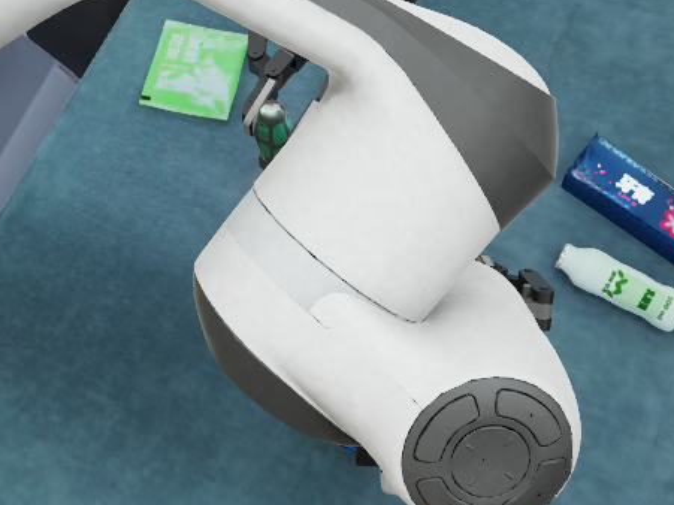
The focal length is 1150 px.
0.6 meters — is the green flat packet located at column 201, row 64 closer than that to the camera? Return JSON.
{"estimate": false}
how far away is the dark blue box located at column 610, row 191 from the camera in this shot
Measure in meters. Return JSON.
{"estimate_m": 1.043}
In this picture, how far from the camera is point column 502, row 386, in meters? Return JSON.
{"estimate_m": 0.441}
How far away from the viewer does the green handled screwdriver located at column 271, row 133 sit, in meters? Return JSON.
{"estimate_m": 0.767}
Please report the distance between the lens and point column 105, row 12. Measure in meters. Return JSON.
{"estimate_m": 1.318}
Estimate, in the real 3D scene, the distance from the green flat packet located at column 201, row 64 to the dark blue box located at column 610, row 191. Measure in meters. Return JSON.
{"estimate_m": 0.407}
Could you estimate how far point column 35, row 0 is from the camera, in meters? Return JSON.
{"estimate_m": 0.411}
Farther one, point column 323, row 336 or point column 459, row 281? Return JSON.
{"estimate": "point column 459, row 281"}
